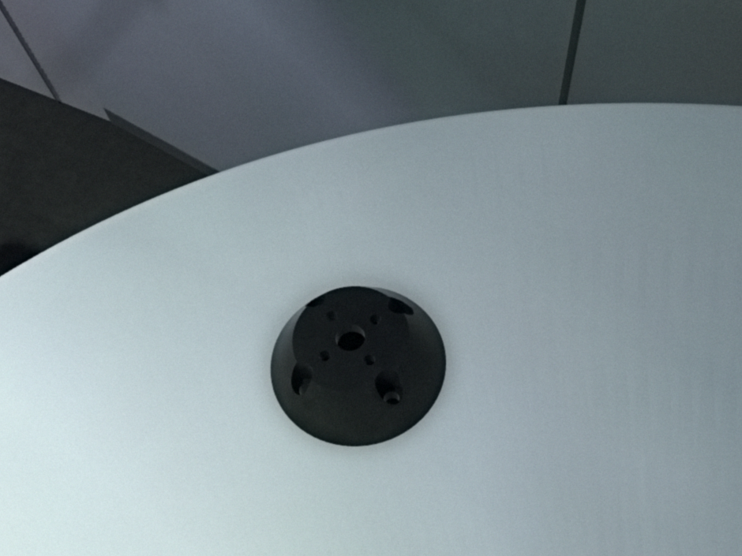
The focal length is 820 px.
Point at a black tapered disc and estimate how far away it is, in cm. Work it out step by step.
Position in the image: (414, 369)
Edge pixels: (270, 366), (445, 366)
Size in the image = 445 − 270 = 175 px
Physical size ≈ 7.3 cm
Depth = focal length × physical size / size in the image = 820 × 7.3 / 175 = 34.2 cm
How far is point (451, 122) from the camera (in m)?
0.39
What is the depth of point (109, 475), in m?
0.35
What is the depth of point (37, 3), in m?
1.62
